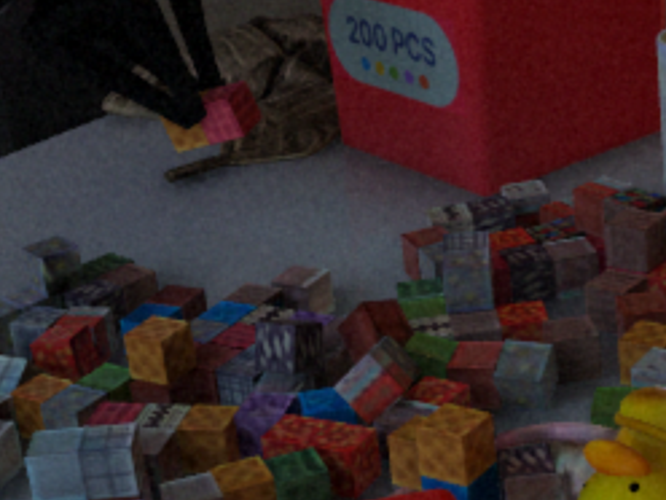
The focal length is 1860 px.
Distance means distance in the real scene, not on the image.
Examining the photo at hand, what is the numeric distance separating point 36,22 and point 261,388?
216 millimetres

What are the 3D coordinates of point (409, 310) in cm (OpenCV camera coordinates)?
(3.3, 2.6, 80.0)

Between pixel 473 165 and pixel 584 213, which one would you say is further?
pixel 473 165

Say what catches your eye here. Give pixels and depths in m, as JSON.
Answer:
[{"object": "pink yellow block", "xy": [229, 122], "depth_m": 0.859}, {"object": "red plastic box", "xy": [441, 28], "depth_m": 0.938}]

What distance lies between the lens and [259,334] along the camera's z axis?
2.479 feet

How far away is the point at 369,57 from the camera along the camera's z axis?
1.004m

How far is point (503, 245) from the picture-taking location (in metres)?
0.852

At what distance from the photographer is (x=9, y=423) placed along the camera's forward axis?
746 millimetres

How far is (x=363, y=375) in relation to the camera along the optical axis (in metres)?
0.718

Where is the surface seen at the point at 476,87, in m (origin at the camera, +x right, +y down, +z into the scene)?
(0.072, -0.081, 0.937)

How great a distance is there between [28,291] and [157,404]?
14.9 cm

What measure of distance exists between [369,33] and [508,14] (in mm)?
93

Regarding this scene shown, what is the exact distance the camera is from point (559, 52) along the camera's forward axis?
37.79 inches

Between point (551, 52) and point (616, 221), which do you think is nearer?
point (616, 221)

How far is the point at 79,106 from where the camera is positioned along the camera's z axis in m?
1.242

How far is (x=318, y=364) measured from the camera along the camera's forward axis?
2.493ft

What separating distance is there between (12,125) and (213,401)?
1.635 ft
